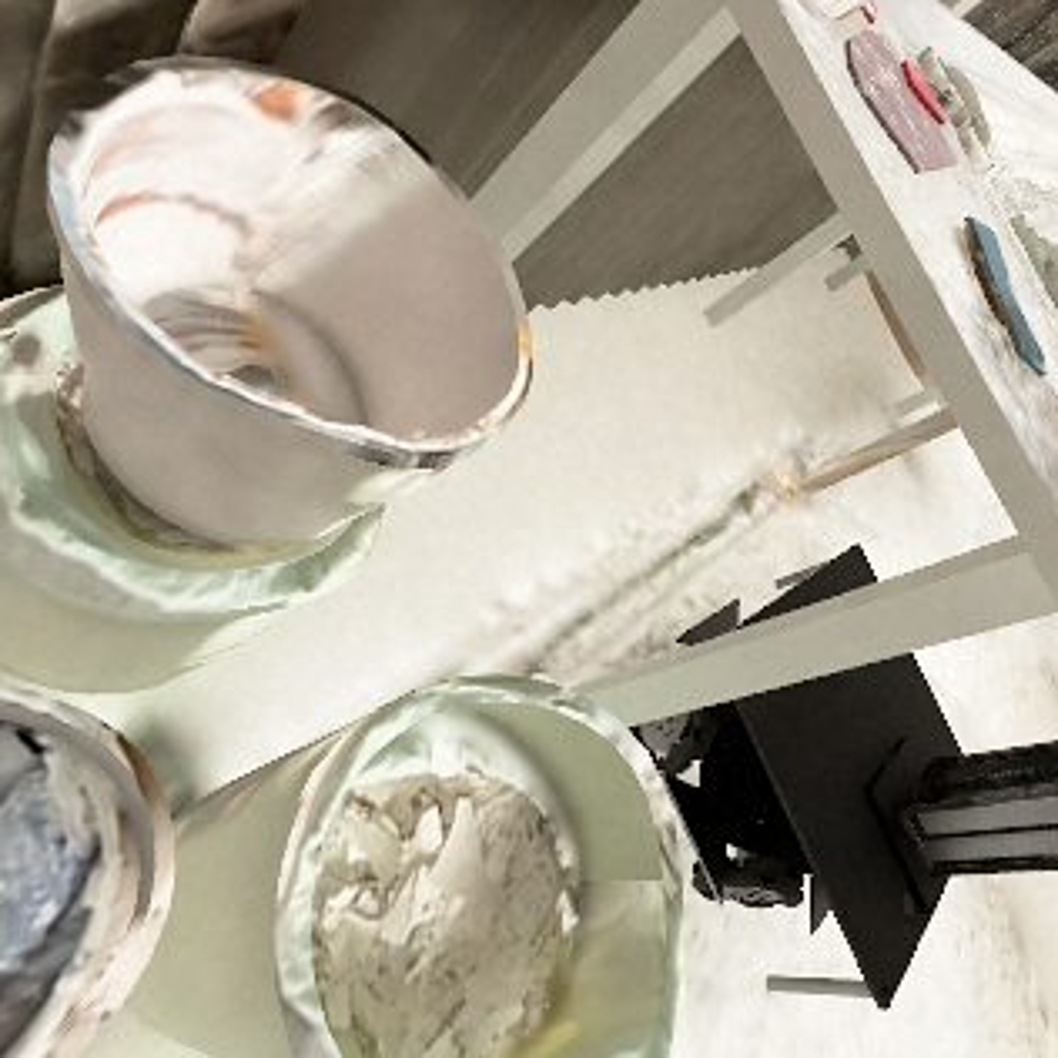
Operator: With the gripper opened to 20 cm, will the large white bucket at pixel (205, 222) fit between the fingers?
[A] No
[B] Yes
Robot: A
